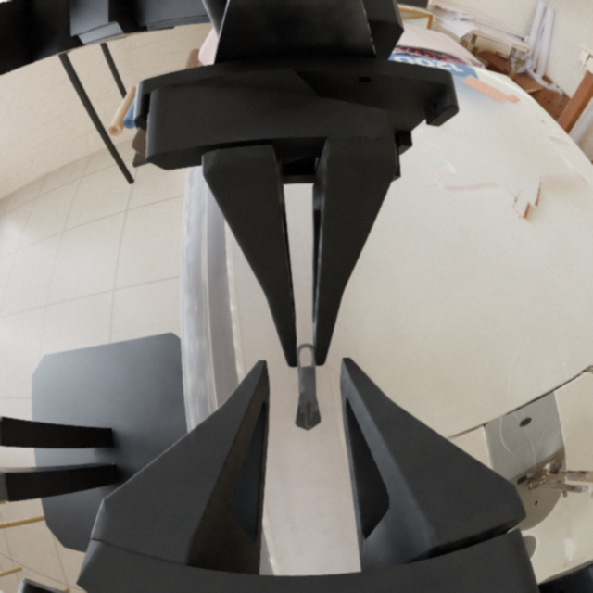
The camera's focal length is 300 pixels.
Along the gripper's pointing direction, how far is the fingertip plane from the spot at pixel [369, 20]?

~2 cm

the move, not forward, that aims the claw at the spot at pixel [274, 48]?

left 1 cm, then up 11 cm

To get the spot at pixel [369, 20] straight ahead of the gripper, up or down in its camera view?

up

